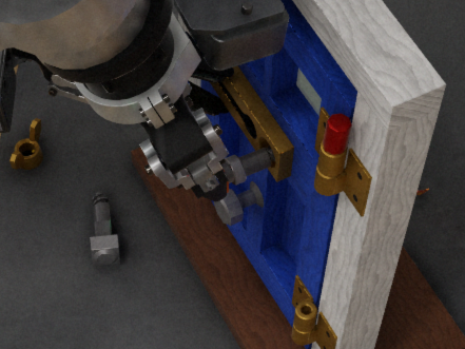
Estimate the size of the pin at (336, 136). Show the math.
Physical size ≈ 2.3 cm
Opposite edges: (333, 154), (341, 112)
Size in the image = √((341 - 333)² + (154 - 112)²) = 43 px
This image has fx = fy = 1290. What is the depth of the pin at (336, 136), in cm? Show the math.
Distance from the camera = focal length · physical size / size in the image = 1290 · 2.3 / 43 = 69.0 cm
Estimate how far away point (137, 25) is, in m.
0.57
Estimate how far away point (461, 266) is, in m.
0.94
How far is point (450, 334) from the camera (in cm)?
89.2
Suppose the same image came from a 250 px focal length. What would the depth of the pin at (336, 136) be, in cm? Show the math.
Distance from the camera = focal length · physical size / size in the image = 250 · 2.3 / 43 = 13.4 cm
